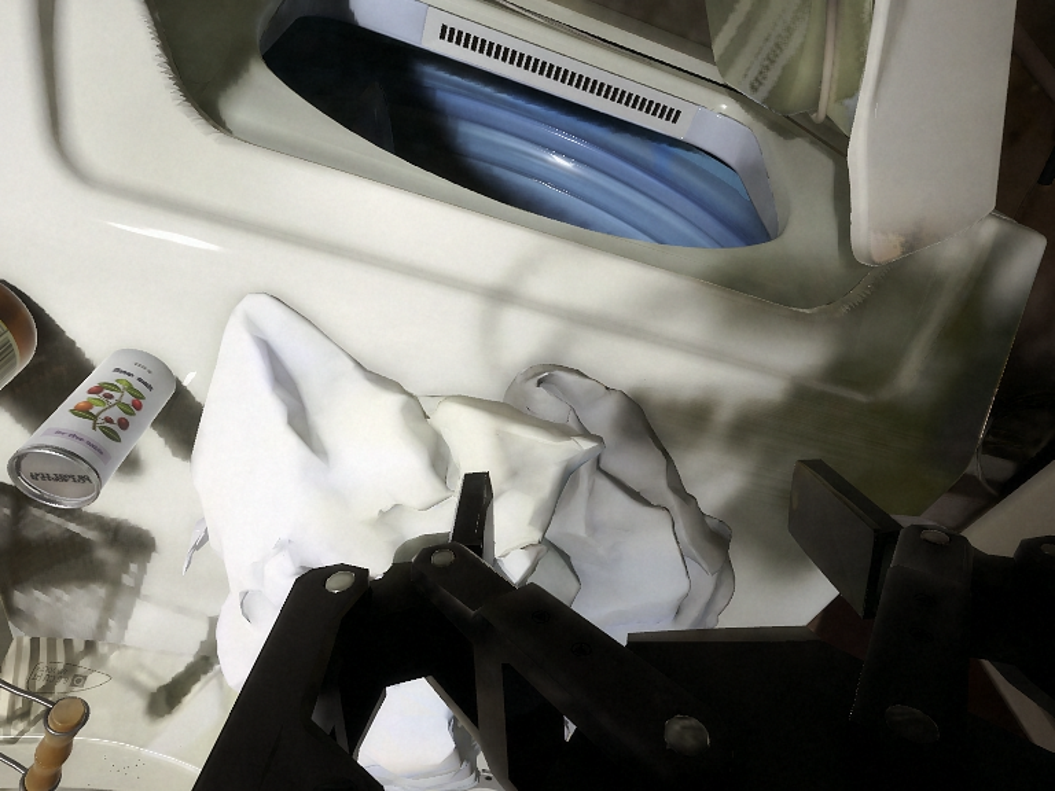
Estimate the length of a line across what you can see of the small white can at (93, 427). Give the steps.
Real size ≈ 4.1 cm
Endpoints: (65, 401), (124, 457)
Size in pixels = √((124 − 65)² + (457 − 401)²) = 81 px
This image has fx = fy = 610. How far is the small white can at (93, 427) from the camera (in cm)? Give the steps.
Distance from the camera = focal length × real size / size in pixels = 610 × 4.1 / 81 = 30.9 cm
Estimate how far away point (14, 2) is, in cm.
29.7
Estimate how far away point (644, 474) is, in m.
0.41
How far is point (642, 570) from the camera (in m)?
0.41
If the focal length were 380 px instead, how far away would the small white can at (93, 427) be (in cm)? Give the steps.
Distance from the camera = focal length × real size / size in pixels = 380 × 4.1 / 81 = 19.2 cm
